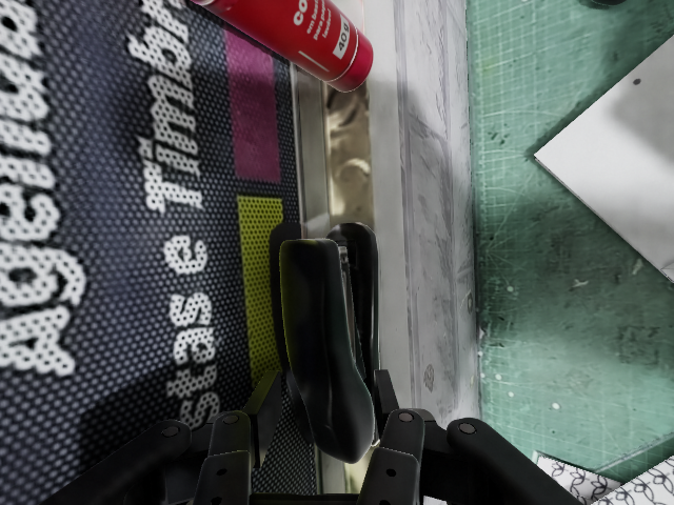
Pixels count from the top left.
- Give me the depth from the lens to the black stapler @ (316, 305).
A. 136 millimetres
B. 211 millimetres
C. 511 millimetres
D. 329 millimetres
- A. 136 millimetres
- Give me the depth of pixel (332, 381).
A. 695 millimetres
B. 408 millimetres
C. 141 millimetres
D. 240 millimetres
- C. 141 millimetres
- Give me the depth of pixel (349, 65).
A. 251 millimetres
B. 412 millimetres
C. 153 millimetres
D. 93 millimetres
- C. 153 millimetres
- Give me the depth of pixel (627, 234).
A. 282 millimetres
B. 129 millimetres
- A. 282 millimetres
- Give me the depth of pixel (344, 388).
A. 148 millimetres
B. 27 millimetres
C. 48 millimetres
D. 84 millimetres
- A. 148 millimetres
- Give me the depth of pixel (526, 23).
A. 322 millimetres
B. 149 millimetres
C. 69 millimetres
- A. 322 millimetres
